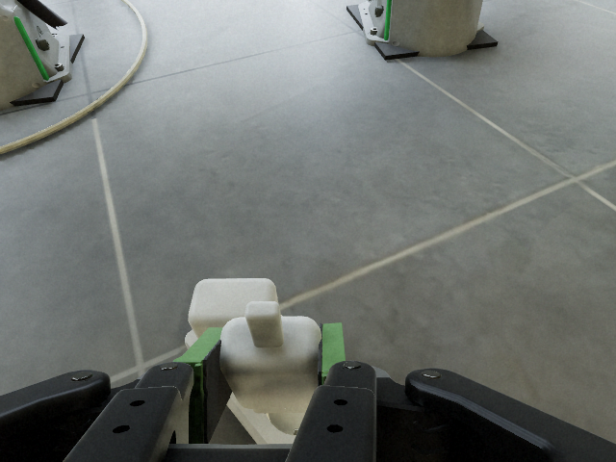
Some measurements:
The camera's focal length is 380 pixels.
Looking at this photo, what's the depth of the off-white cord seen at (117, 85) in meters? 0.488 m
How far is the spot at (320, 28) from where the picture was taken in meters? 0.610 m
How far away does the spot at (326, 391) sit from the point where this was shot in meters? 0.070 m
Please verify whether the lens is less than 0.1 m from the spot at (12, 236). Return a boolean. false
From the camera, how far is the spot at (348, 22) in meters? 0.623 m
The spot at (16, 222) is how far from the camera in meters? 0.339 m
